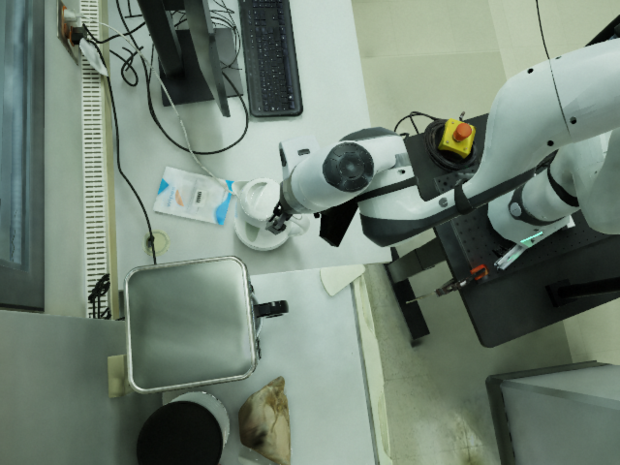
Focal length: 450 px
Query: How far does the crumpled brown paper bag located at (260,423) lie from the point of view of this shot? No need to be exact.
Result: 0.97 metres.
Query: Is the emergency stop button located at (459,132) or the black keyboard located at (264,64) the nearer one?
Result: The emergency stop button.
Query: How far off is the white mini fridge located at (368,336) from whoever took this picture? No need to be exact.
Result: 1.11 metres.
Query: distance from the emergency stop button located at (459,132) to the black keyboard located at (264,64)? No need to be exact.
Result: 0.61 metres.
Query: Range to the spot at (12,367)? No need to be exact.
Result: 0.54 metres.
